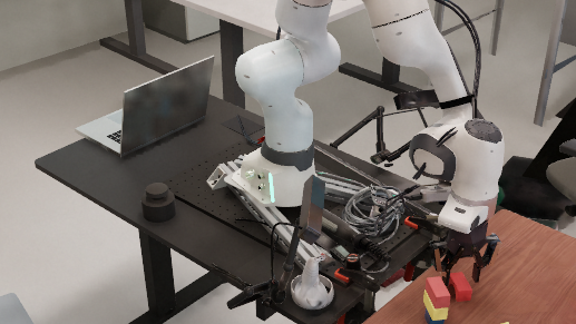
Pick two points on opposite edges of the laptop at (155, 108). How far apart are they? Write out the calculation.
Real size ≈ 37.1 cm
Edge pixels: (89, 140), (210, 83)
Apparent size = √((210 − 89)² + (140 − 83)²) = 134 px
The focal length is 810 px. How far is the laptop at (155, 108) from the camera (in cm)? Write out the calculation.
Depth = focal length × real size ÷ apparent size = 810 × 37.1 ÷ 134 = 224.3 cm
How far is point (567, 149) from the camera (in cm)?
220.7
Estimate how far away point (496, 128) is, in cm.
146.8
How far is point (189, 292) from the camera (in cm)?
274.6
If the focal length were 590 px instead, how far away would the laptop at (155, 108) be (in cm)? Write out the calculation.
Depth = focal length × real size ÷ apparent size = 590 × 37.1 ÷ 134 = 163.4 cm
